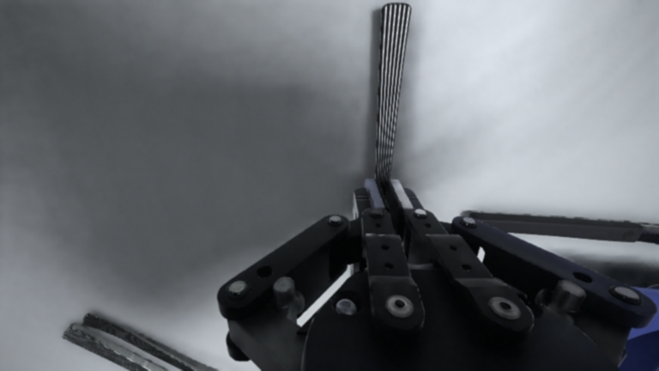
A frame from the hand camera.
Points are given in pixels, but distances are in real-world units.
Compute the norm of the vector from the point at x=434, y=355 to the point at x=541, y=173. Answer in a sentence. A straight line from the point at x=434, y=355 to the point at x=541, y=173 would be 15.7 cm long.
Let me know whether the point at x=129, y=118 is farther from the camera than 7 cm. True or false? True.
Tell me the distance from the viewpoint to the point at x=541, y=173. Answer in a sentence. Along the camera's viewing axis, the point at x=541, y=173 is 17.3 cm out.
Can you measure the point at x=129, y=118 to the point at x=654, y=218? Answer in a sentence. Going straight from the point at x=129, y=118 to the point at x=654, y=218 covers 32.8 cm.
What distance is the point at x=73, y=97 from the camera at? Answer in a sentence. Relative to the camera, the point at x=73, y=97 sits at a depth of 15.2 cm.
